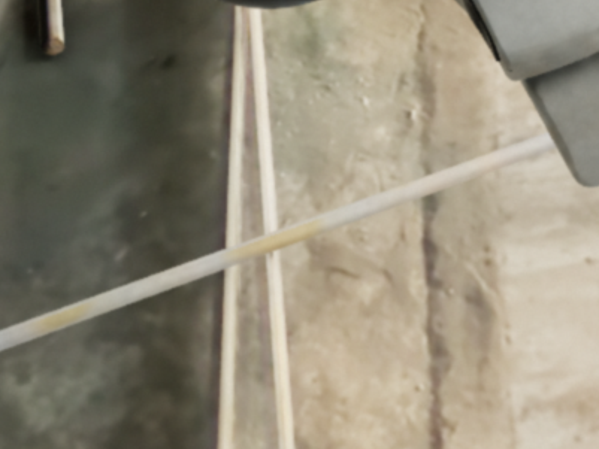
Q: Can you tell how far the long grey rod at (466, 170) is from the camera?
a. 84 cm
b. 418 cm
c. 244 cm
d. 143 cm
A: a
Q: Measure the spot at pixel (75, 314) to the spot at pixel (444, 182), straight line.
a. 6 cm
b. 23 cm
c. 12 cm
A: b
Q: Along the viewing direction, how far away is the spot at pixel (363, 208)?
a. 83 cm
b. 139 cm
A: a
